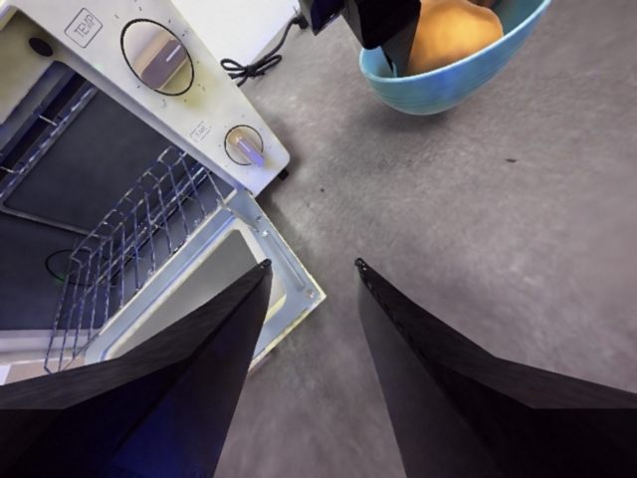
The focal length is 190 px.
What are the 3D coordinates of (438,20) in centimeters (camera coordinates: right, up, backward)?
(7.8, 14.3, -12.6)

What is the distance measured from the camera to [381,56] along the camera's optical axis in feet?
0.60

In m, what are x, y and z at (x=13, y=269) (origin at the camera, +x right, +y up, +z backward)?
(-0.369, -0.037, -0.234)

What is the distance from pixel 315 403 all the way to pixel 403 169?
216mm

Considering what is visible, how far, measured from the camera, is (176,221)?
0.979 ft

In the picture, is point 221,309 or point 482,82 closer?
point 221,309

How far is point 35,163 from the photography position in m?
0.25

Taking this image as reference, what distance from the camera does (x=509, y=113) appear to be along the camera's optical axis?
165 mm

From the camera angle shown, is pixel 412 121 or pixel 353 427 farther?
pixel 412 121

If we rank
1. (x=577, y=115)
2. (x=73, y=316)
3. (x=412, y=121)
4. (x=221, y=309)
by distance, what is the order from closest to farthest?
(x=221, y=309) < (x=577, y=115) < (x=412, y=121) < (x=73, y=316)

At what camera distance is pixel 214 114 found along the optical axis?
164 mm

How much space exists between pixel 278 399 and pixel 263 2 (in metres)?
0.82

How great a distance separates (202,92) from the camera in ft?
0.50

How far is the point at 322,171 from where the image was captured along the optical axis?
241 mm

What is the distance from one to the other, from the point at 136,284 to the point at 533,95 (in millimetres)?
384

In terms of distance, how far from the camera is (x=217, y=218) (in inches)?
8.68

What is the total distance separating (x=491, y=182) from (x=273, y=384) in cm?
24.3

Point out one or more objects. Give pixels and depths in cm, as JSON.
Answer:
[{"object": "black power cord", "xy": [251, 71], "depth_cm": 42.3}]
